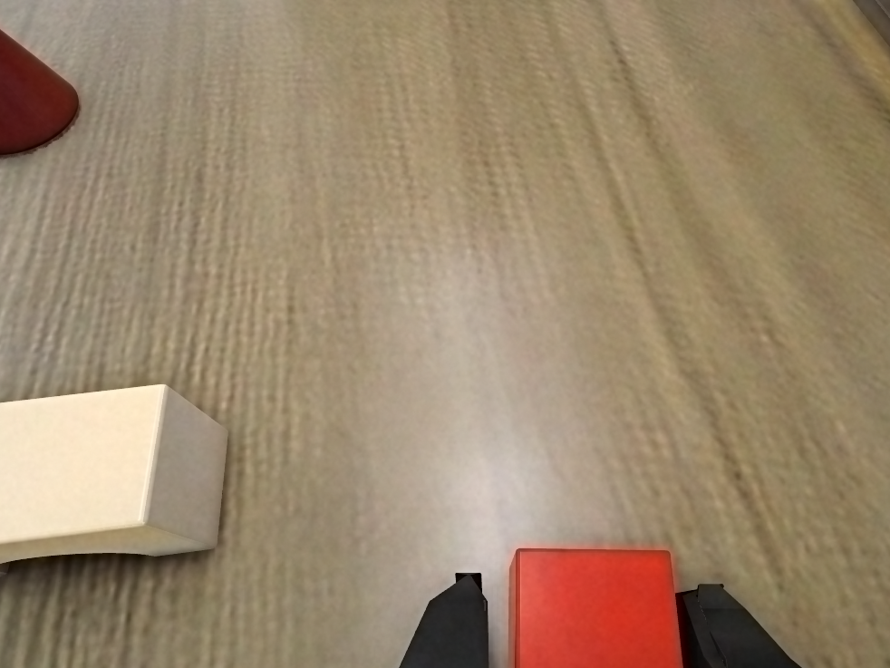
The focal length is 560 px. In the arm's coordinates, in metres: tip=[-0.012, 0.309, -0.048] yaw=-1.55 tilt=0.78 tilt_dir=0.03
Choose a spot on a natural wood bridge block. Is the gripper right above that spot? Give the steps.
Natural wood bridge block: at (40, 461)
Going straight down, the gripper lands at: (574, 626)
Gap right in the image ≈ -0.104 m
Gap up in the image ≈ 0.028 m
Image right, in the arm's axes = (cos(yaw), sin(yaw)) = (cos(-1.55), sin(-1.55)) = (0.021, -1.000)
Image up, in the arm's axes = (-sin(yaw), cos(yaw)) = (1.000, 0.021)
Move = gap right · image right + gap up · image up = -0.104 · (0.021, -1.000) + 0.028 · (1.000, 0.021) = (0.026, 0.105) m
Target = tip + move = (-0.012, 0.309) + (0.026, 0.105) = (0.014, 0.414) m
Distance to move = √(0.026² + 0.105²) = 0.108 m
Lined up (within 0.02 m)? 0.108 ≥ 0.02, so no
